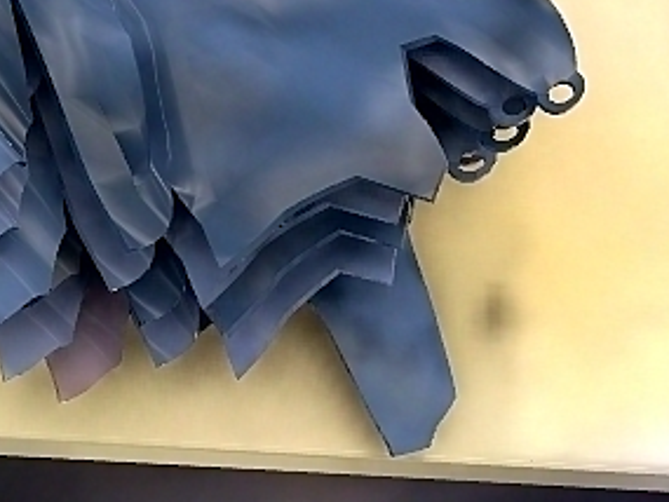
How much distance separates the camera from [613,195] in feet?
1.21

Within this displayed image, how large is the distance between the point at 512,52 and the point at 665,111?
10.1 cm

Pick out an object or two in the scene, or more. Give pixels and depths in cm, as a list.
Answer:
- dark jagged sheets (151, 43): 29.6 cm

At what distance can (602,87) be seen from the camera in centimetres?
37.8

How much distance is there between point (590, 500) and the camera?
112.0 cm

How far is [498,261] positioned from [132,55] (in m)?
0.12

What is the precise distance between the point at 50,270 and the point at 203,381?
0.07m

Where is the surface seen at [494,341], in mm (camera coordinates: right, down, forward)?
(40, 23, 351)

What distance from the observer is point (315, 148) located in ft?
0.94

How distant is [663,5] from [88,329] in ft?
0.62

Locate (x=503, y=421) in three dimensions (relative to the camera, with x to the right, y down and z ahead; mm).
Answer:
(42, 42, 345)

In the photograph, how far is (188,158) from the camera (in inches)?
11.24

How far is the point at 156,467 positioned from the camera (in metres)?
1.06

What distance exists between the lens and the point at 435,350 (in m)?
0.34

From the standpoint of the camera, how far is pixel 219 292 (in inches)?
11.08
